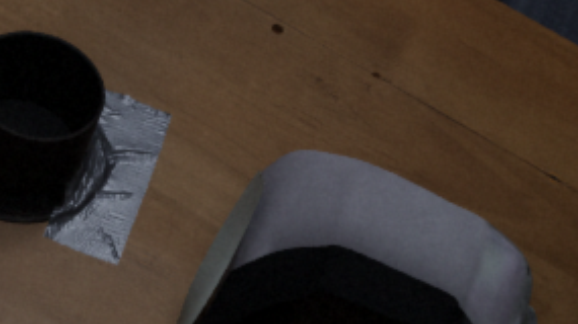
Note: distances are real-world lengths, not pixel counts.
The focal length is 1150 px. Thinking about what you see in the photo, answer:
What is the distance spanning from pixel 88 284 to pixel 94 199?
0.060 metres

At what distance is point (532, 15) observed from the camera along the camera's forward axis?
2359mm

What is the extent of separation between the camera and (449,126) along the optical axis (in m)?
0.841

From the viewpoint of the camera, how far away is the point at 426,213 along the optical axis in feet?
2.202

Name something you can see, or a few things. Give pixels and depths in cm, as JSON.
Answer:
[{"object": "black cup holder", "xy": [67, 165], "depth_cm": 66.1}, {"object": "white headset", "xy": [366, 244], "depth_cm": 65.2}]

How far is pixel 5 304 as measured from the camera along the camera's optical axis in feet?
2.079

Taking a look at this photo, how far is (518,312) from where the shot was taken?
688mm

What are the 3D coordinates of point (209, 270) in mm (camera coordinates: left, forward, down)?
(44, 643, 61)

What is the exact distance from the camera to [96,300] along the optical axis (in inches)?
25.85

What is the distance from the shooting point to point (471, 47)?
89.8 cm

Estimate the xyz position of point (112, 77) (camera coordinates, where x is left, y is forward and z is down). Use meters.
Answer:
(0.116, 0.757, -0.056)

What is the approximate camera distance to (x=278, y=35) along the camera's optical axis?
83.4 centimetres

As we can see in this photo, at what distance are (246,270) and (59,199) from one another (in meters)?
0.121

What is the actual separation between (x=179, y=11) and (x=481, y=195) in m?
0.245
